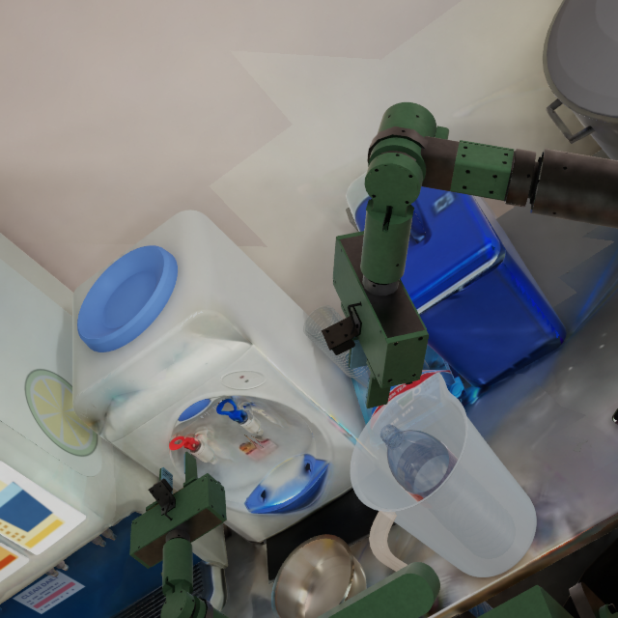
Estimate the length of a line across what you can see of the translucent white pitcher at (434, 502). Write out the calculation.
True span ≈ 30.6 cm
Endpoints: (372, 416), (488, 577)
Apparent span = √((488 − 372)² + (577 − 416)²) = 198 px
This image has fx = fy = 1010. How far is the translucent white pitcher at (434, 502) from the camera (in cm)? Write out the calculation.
Distance = focal length × true span ÷ apparent span = 1010 × 30.6 ÷ 198 = 156.1 cm
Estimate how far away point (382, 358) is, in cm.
97.9
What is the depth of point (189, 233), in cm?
172.2
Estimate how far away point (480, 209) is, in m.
1.685
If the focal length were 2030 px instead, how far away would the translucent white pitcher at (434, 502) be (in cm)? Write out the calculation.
Distance = focal length × true span ÷ apparent span = 2030 × 30.6 ÷ 198 = 313.7 cm
